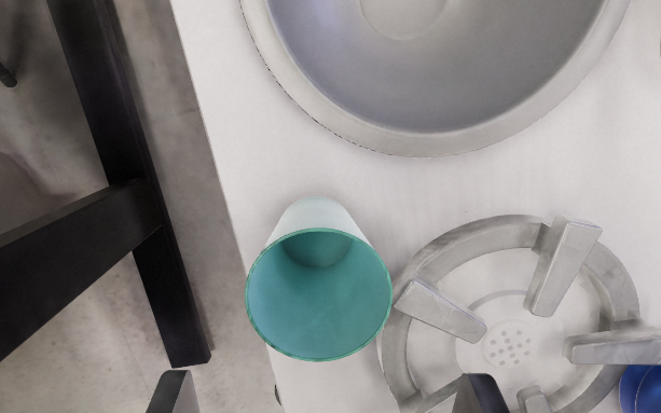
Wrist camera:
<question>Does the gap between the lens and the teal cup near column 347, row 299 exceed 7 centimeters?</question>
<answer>Yes.</answer>
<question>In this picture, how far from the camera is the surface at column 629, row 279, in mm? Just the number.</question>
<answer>198</answer>
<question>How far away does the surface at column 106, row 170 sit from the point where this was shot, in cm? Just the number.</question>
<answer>58.9</answer>
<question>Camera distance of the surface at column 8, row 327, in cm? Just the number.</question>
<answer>30.4</answer>
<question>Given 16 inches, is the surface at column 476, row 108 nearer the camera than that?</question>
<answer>Yes.</answer>
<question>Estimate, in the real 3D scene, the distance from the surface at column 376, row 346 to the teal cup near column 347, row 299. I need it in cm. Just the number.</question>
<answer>6.7</answer>
